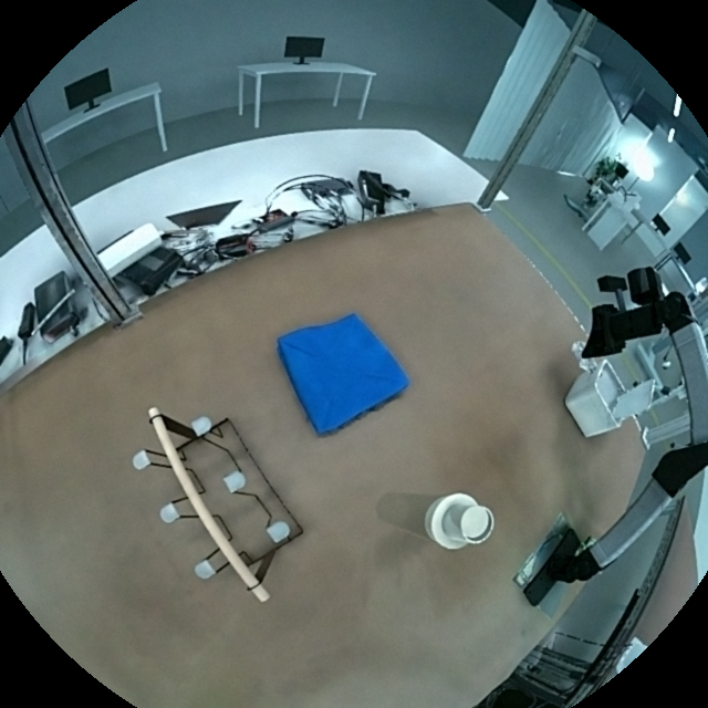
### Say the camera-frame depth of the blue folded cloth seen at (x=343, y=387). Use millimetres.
495

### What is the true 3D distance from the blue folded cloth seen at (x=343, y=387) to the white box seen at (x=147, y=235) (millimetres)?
597

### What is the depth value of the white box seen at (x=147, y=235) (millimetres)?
528

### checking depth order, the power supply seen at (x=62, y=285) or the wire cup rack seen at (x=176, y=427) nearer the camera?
wire cup rack

